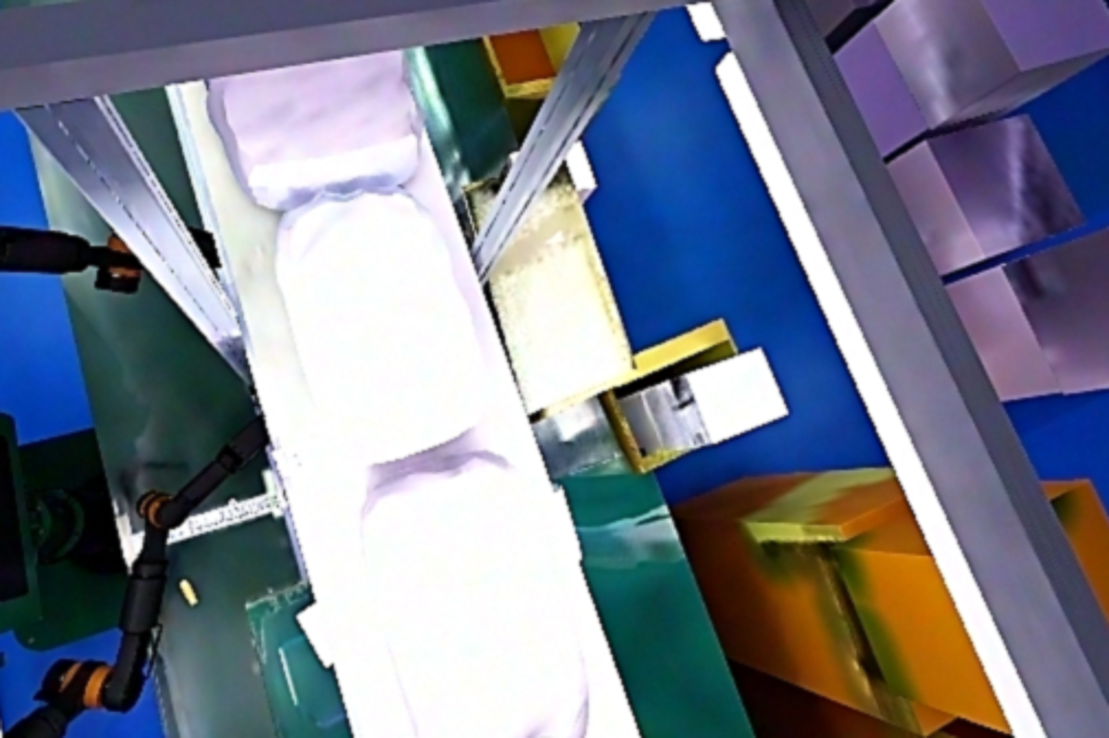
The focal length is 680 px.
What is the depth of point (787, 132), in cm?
63.3
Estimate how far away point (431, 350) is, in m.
0.98
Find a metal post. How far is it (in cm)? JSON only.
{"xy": [88, 159], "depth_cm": 50.2}
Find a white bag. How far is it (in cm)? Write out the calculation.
Location: (497, 717)
Edges: (386, 646), (564, 592)
Size in the image = sqrt((564 - 386)**2 + (646 - 592)**2) = 186 px
Real size ~ 25.2 cm
Depth = focal length * real size / size in the image = 680 * 25.2 / 186 = 92.1 cm
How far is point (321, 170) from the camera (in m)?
1.04
